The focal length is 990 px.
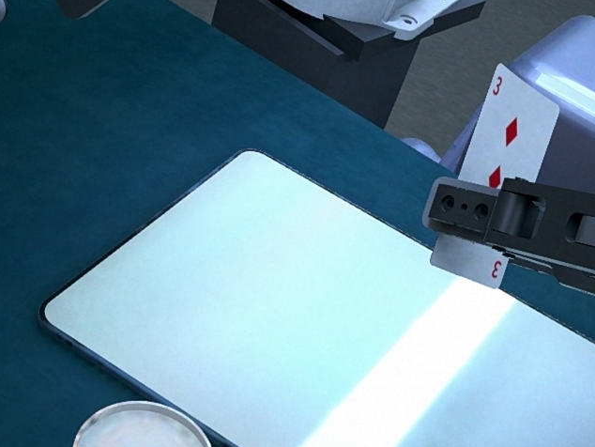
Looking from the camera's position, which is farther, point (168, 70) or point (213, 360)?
point (168, 70)

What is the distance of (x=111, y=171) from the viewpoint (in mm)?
634

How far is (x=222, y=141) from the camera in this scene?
69.5cm

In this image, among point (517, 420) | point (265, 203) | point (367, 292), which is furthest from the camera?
point (265, 203)

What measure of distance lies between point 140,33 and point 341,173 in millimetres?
203

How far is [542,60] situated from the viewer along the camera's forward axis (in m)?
0.874

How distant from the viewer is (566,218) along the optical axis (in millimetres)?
327

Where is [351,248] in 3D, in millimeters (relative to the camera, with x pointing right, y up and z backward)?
(34, -16, -634)

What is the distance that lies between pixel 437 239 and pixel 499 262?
5.1 cm

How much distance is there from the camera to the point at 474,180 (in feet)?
1.359

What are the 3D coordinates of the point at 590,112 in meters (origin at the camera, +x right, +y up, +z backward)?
(0.249, 0.094, -0.843)

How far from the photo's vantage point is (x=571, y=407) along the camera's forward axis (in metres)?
0.579

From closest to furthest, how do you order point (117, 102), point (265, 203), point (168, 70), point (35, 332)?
1. point (35, 332)
2. point (265, 203)
3. point (117, 102)
4. point (168, 70)

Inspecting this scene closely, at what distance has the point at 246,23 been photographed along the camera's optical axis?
2.946ft

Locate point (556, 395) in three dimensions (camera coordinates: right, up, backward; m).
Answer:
(0.152, -0.101, -0.582)

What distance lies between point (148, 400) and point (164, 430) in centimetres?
11.7

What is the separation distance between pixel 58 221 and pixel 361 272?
0.613 ft

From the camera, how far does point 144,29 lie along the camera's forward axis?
781 millimetres

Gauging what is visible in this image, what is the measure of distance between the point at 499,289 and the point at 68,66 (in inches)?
13.41

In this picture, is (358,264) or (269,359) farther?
(358,264)

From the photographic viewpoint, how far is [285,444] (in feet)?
1.634

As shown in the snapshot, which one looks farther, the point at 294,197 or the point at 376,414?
the point at 294,197

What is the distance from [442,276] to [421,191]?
0.098 meters
